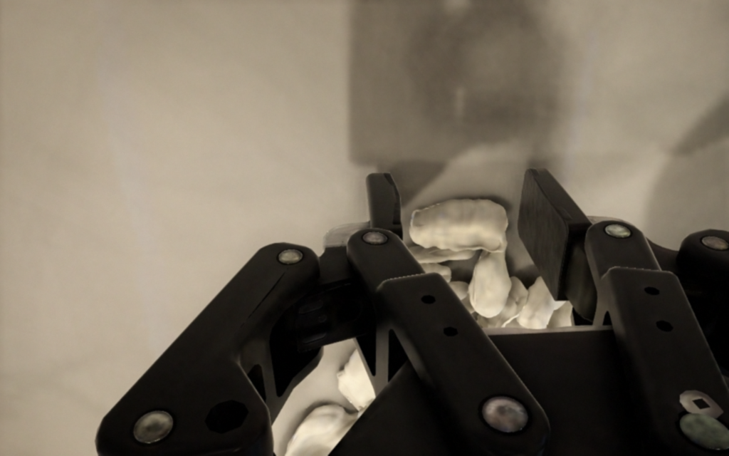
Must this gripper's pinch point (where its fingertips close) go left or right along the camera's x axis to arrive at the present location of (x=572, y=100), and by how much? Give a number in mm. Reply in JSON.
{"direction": "right", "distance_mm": 34}

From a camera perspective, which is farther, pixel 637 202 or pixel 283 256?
pixel 637 202

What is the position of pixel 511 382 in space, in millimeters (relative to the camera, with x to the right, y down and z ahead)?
(20, 21, 81)

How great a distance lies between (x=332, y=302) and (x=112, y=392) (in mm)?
131

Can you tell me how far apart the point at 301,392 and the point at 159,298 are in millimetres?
63

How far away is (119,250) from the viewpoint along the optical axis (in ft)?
0.610

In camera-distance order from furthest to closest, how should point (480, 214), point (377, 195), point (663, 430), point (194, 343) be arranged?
point (480, 214), point (377, 195), point (194, 343), point (663, 430)

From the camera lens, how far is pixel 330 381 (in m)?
0.216

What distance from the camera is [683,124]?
6.94 inches

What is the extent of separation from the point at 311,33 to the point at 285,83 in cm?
1.6

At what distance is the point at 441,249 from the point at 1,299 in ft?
0.474

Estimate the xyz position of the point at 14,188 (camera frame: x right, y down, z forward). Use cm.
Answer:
(-10.4, -1.2, 17.4)

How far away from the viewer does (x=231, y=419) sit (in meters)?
0.085

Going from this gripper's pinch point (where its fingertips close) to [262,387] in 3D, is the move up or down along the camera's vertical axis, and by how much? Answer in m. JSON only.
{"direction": "down", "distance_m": 0.038}

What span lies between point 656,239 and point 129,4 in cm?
17.5

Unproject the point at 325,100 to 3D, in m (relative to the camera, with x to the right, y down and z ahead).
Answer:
(-0.011, -0.036, 0.167)

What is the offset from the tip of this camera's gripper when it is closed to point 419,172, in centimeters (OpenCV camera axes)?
(-1.0, -0.8, 0.5)

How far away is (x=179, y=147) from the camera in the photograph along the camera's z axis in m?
0.171

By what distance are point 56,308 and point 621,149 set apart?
0.189 meters

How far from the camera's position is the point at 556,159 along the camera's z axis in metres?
0.179

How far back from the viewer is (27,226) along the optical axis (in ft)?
0.591

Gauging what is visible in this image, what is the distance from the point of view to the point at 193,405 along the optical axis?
0.275 feet

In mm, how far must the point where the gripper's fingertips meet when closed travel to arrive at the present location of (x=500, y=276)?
32

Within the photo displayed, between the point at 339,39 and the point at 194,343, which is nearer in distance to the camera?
the point at 194,343

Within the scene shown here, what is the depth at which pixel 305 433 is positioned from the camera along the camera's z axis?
0.216m

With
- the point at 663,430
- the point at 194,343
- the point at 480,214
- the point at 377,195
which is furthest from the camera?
the point at 480,214
